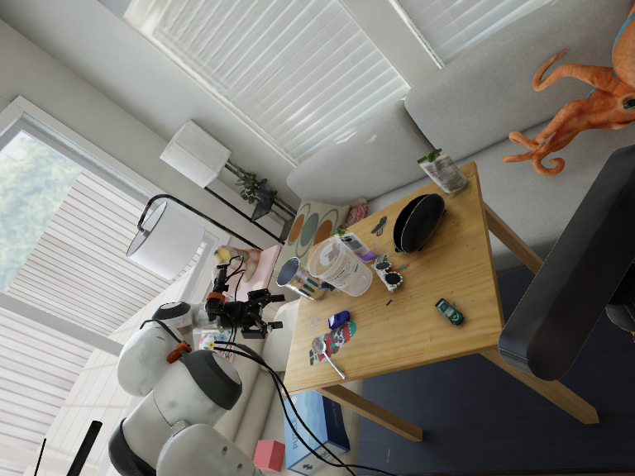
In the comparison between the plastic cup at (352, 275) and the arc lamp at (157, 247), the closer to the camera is the plastic cup.
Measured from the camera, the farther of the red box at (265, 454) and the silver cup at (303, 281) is the red box.
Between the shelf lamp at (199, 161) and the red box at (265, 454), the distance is 163 cm.
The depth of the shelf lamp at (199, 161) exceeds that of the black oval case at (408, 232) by 149 cm.
